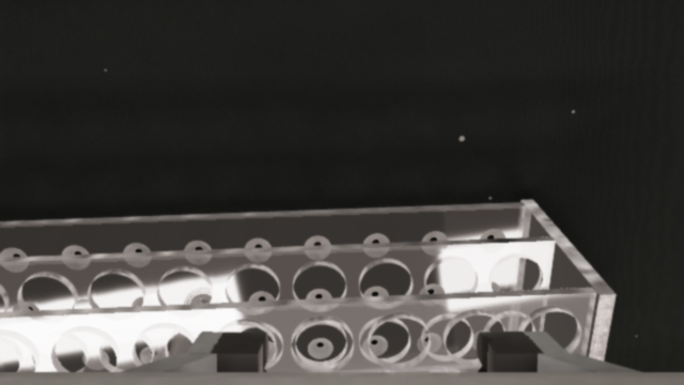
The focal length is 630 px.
[request] If I'm looking through this camera, how far away is point x=648, y=118 (centimetres)? No need to be exact. Spell it out.
[reply] Twenty-five centimetres
[request] Let me know the depth of point x=333, y=362. I need it in centimetres. No need to be exact. Spell it out.
[reply] Twenty-four centimetres
[request] Which has the larger distance to the camera, point x=218, y=370 or point x=144, y=72?
[reply] Point x=144, y=72
